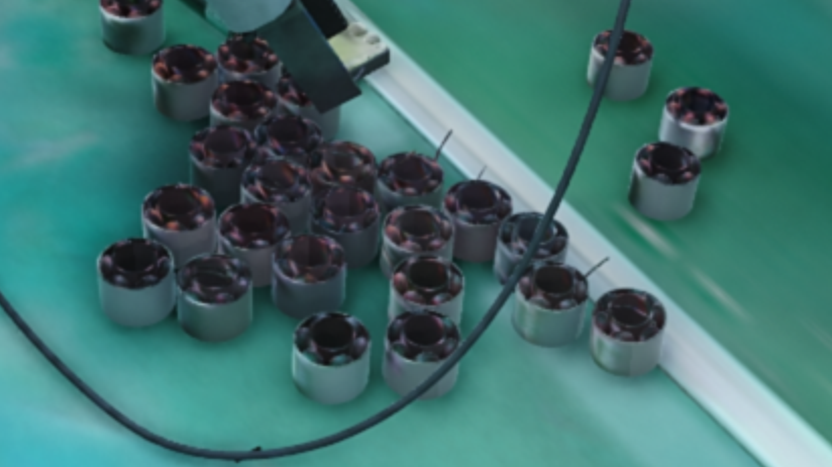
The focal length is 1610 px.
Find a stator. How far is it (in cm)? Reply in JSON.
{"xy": [176, 85], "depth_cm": 108.8}
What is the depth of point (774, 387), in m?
0.986
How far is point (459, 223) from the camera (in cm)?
101.8
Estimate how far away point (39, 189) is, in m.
1.049
